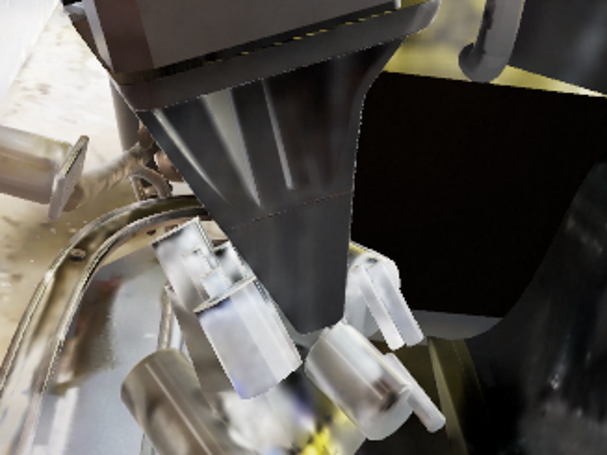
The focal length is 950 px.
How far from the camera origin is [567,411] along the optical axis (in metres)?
0.30

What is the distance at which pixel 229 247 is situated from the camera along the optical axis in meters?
0.26

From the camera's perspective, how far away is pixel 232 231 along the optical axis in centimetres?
18.9

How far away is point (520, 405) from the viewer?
322mm

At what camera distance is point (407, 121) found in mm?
348

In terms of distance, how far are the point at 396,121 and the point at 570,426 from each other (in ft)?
0.40

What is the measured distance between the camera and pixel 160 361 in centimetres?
25.9

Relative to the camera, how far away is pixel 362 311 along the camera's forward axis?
0.903ft

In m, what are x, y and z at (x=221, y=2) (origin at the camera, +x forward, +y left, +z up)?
(0.138, 0.012, 0.033)

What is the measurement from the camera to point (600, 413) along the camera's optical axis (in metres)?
0.28

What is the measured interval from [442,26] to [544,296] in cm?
13.0

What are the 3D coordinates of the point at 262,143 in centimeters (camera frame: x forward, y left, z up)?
(18.5, 0.8, 1.6)

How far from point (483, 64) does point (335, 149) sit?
12.7 cm

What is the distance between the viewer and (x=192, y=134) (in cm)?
17.4

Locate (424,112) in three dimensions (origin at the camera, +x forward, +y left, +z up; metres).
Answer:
(0.347, -0.044, 0.042)
